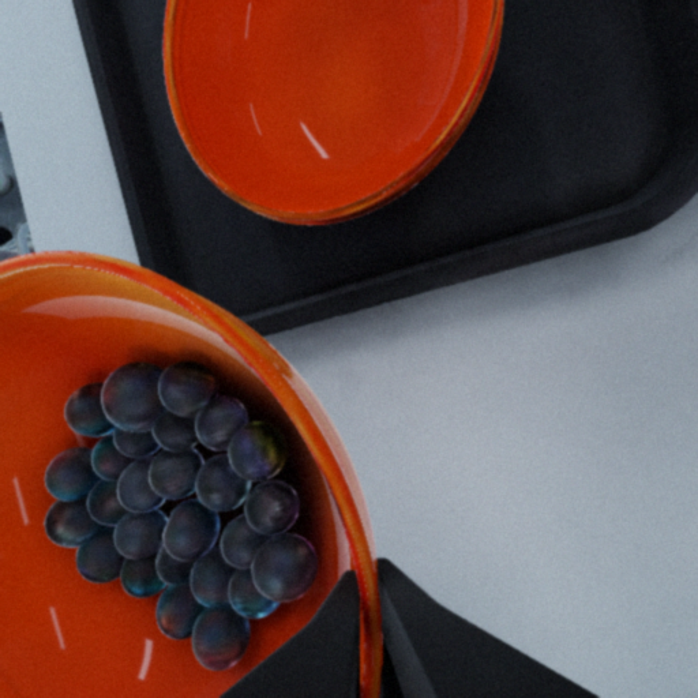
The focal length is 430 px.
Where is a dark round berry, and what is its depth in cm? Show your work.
Location: (276, 573)
Edges: (261, 544), (307, 590)
Apparent size = √((307 − 261)² + (590 − 544)²) = 65 px
Actual size ≈ 1.8 cm
Depth = focal length × actual size / apparent size = 430 × 1.8 / 65 = 11.9 cm
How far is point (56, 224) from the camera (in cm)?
32.9
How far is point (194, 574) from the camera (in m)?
0.136
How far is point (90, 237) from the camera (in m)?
0.319
